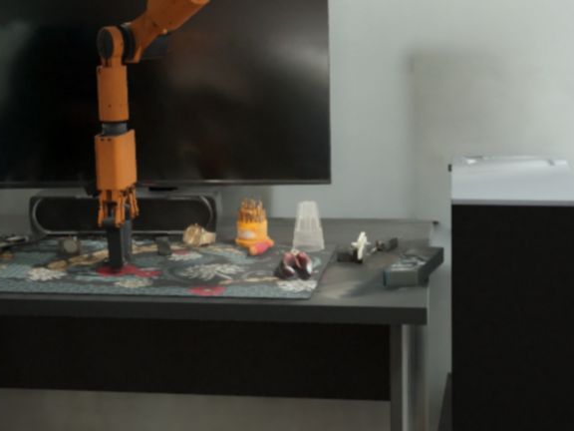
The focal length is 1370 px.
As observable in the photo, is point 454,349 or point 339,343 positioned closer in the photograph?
point 454,349

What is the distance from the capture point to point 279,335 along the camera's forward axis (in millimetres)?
2515

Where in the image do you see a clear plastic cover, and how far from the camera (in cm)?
(307,220), 222.1 cm

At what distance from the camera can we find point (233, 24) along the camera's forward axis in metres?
2.33

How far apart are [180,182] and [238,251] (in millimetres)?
214

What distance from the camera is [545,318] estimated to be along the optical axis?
194.0 centimetres

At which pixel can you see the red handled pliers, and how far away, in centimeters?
(307, 261), 205.9 centimeters

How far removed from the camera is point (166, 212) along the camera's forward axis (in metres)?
2.36

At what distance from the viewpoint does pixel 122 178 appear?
206.1cm

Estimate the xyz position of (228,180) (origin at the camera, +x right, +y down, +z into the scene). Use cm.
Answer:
(-10.1, -6.1, 237.8)

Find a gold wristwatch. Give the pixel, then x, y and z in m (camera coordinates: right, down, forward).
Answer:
[201, 237], at (-0.140, 0.037, 2.262)

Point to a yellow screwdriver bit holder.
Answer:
(252, 219)

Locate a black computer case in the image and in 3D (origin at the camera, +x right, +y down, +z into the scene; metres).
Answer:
[518, 264], at (0.326, 0.069, 1.933)

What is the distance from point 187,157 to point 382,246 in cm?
39.3

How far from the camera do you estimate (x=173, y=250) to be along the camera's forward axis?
2.26 metres

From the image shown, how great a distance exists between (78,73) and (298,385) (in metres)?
0.69

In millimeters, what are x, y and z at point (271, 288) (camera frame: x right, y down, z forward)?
(-22, 107, 1998)

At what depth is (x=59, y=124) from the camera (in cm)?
238.0

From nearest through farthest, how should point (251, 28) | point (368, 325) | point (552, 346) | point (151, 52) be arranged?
point (552, 346)
point (151, 52)
point (251, 28)
point (368, 325)

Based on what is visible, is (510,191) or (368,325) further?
(368,325)

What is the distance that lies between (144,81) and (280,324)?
512mm

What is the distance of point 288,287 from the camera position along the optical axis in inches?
78.79
